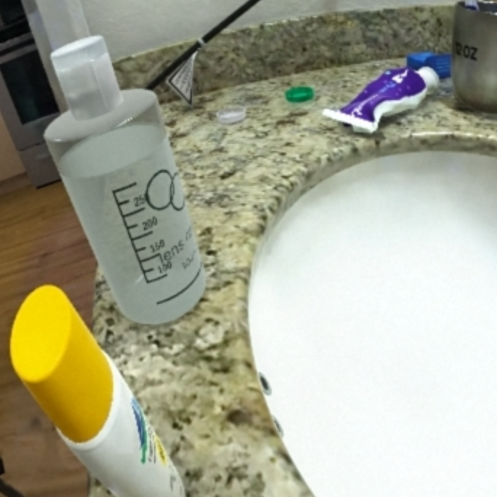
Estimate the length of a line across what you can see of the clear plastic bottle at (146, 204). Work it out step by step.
Real size ≈ 5.6 cm
Edges: (83, 229), (182, 191)
Apparent size = √((182 − 83)² + (229 − 191)²) = 106 px
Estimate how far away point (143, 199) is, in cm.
21.3
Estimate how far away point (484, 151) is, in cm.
38.7
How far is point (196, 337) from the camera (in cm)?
26.1
